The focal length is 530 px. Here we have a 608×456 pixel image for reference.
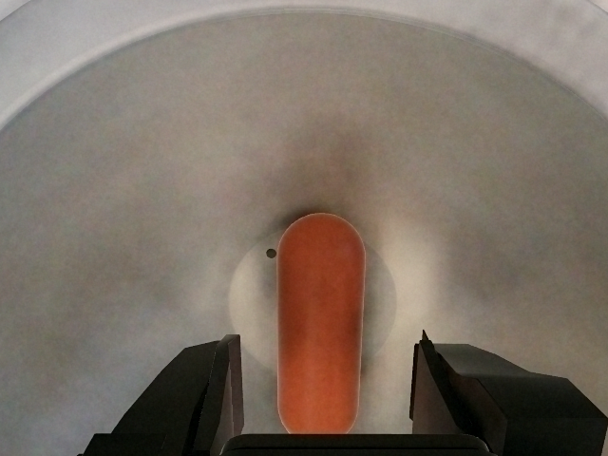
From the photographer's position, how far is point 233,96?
0.351ft

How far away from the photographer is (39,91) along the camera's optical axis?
77 mm

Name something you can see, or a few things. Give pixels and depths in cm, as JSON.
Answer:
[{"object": "toy sausage", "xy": [317, 299], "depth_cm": 12.3}]

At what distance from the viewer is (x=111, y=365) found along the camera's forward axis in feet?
0.450

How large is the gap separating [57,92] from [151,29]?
0.060 feet

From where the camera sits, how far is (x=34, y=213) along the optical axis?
105 mm

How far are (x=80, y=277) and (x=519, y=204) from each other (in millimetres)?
102

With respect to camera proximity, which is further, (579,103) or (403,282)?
(403,282)

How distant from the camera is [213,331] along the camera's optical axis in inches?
5.97

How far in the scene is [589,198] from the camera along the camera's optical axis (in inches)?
3.91

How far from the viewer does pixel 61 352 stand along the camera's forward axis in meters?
0.126

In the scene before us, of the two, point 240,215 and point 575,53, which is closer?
point 575,53

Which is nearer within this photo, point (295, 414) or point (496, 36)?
point (496, 36)

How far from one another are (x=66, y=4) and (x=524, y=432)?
8.8cm

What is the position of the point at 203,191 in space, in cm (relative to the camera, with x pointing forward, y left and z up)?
(13.2, 2.5, 0.9)

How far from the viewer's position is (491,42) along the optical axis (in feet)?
0.244

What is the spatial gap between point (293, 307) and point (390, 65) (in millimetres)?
60

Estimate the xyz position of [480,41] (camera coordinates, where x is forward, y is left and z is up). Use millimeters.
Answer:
(75, -25, 26)
